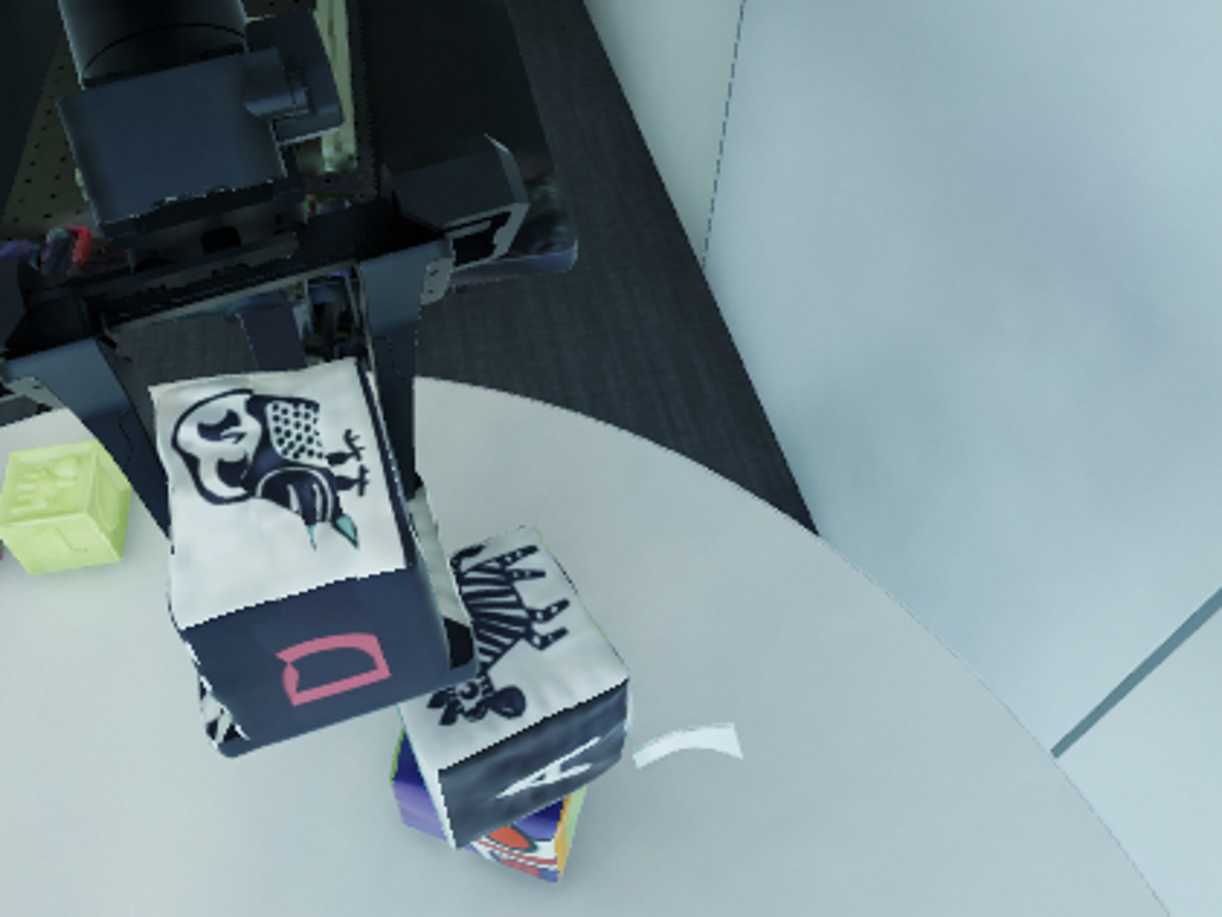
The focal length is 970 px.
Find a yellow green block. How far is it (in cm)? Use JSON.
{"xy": [85, 512], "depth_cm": 53.6}
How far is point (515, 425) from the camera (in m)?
0.624
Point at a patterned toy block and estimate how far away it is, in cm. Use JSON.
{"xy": [268, 471], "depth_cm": 25.8}
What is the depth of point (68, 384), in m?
0.273
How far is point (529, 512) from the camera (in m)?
0.580
